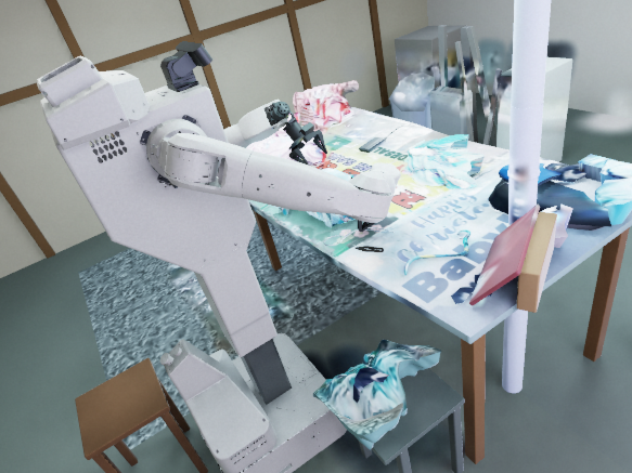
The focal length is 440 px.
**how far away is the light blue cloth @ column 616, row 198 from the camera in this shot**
approx. 1.33 m

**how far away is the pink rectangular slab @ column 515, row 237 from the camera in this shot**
approx. 1.25 m

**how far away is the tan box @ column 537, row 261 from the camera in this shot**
approx. 1.11 m

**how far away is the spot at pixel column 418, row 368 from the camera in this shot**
approx. 1.39 m

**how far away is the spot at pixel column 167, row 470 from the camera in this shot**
approx. 1.87 m

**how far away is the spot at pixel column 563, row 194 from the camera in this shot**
approx. 1.41 m

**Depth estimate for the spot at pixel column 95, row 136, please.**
approx. 1.01 m

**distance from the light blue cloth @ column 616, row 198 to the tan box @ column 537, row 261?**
approx. 0.44 m

